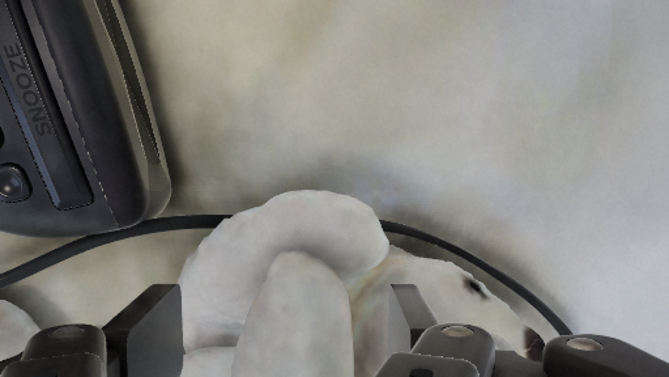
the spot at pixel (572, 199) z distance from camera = 8.4 in.
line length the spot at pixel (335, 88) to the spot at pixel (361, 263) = 2.2 in.
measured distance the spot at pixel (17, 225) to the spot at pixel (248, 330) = 3.3 in.
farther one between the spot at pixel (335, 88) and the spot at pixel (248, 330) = The spot at pixel (335, 88).
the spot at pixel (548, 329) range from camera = 9.0 in.
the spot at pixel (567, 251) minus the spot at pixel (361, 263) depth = 2.2 in.
